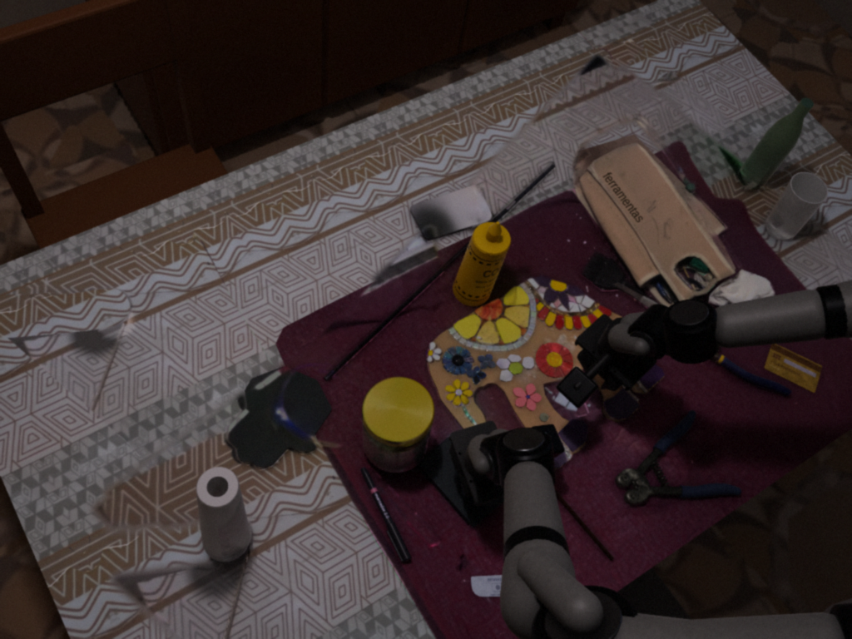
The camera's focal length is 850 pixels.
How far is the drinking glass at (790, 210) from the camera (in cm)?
139.8
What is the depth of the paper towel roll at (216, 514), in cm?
101.3
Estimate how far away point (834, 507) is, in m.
2.14
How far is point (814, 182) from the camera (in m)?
1.45
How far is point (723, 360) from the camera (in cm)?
135.7
